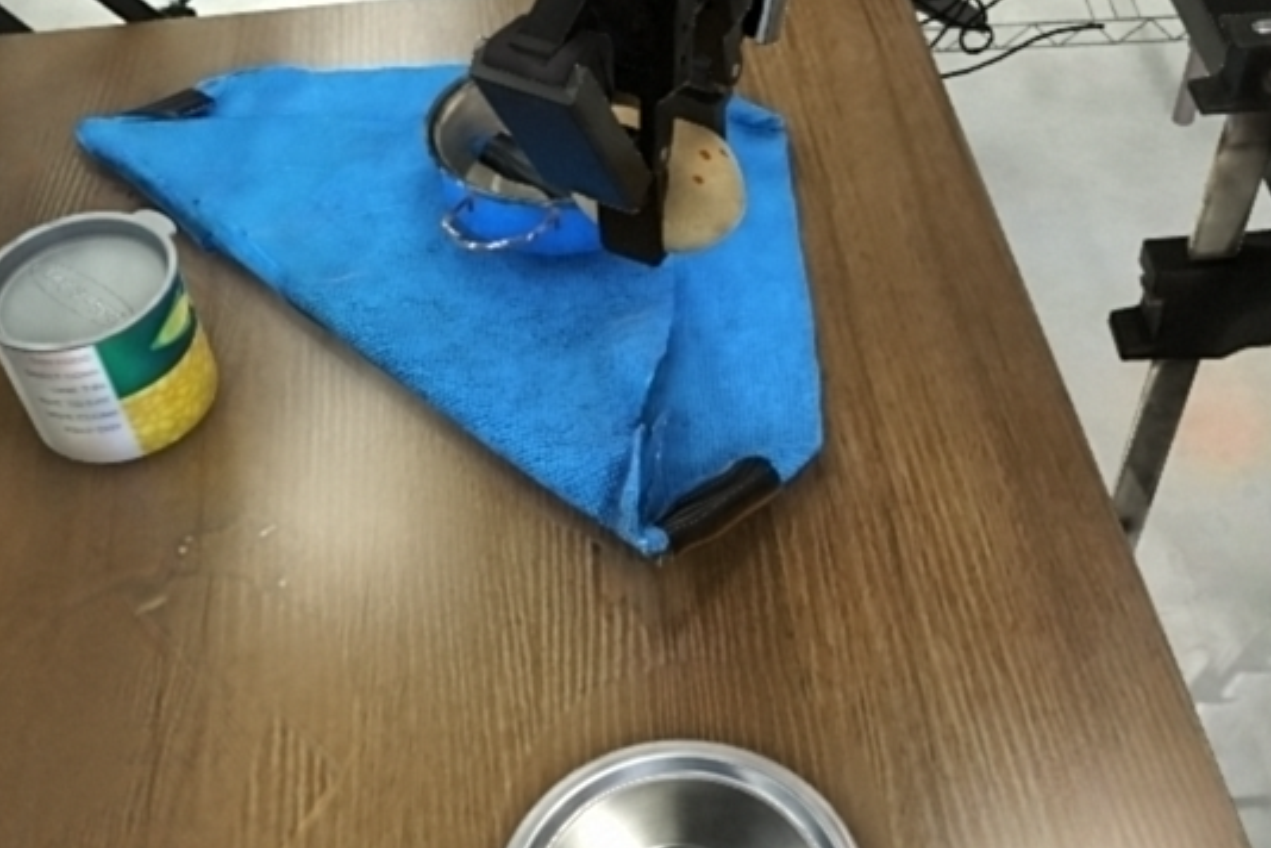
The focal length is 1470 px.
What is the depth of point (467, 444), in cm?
49.4
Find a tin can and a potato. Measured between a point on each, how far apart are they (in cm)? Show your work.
Tin can: pixel (170, 387), depth ≈ 48.7 cm
Potato: pixel (710, 208), depth ≈ 43.0 cm
Gap across the image ≈ 18.3 cm
Depth gap = 48.7 - 43.0 = 5.7 cm
Distance = sqrt(gap across the image^2 + depth gap^2) = sqrt(18.3^2 + 5.7^2) = 19.2 cm
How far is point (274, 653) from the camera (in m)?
0.44
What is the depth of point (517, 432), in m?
0.48
